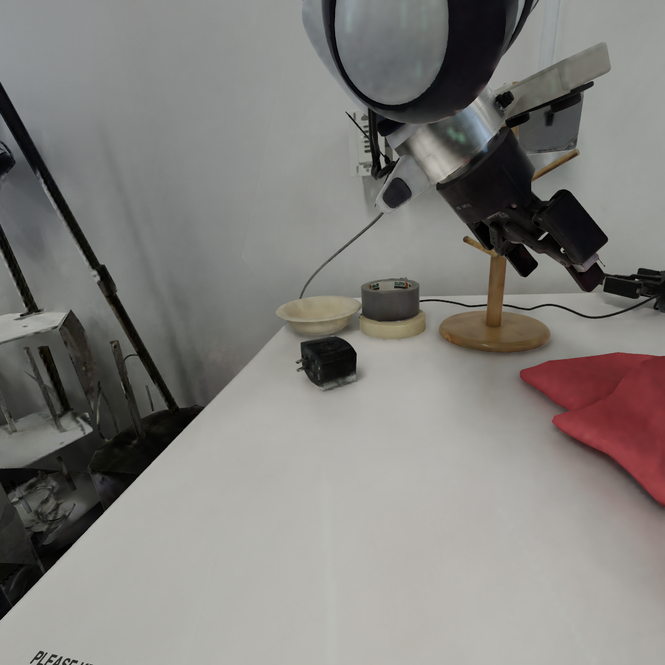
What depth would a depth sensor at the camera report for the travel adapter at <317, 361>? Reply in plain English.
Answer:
Along the camera's viewing axis, the travel adapter at <317, 361> is 45.4 centimetres out.
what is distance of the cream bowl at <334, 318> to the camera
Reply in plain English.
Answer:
The distance from the camera to the cream bowl at <334, 318> is 61.8 centimetres.
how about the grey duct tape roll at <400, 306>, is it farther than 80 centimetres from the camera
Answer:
no
